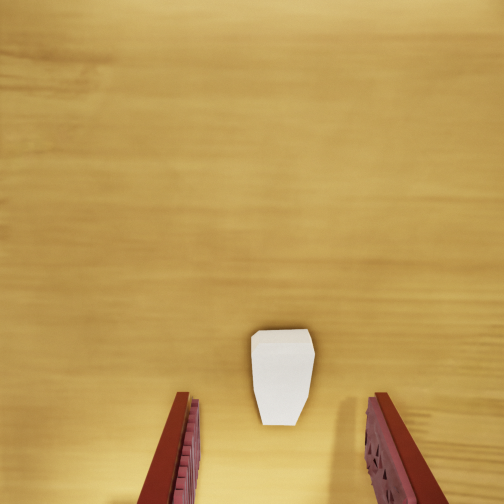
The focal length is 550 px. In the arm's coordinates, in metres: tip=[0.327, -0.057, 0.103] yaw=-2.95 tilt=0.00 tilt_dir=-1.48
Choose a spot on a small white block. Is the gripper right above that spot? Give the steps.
Small white block: pixel (286, 396)
Where the gripper would land: (278, 391)
Error right in the picture ≈ 0.003 m
Error up in the picture ≈ -0.002 m
Picture right, in the arm's axes = (cos(yaw), sin(yaw)) = (cos(-2.95), sin(-2.95)) = (-0.982, -0.190)
Picture up, in the arm's axes = (-sin(yaw), cos(yaw)) = (0.190, -0.982)
Move = error right × picture right + error up × picture up = 0.003 × (-0.982, -0.190) + (-0.002) × (0.190, -0.982) = (-0.003, 0.001) m
Target = tip + move = (0.327, -0.057) + (-0.003, 0.001) = (0.324, -0.056) m
Length of the move = √((-0.003)² + 0.001²) = 0.003 m
Lined up (within 0.02 m)? 0.003 < 0.02, so yes
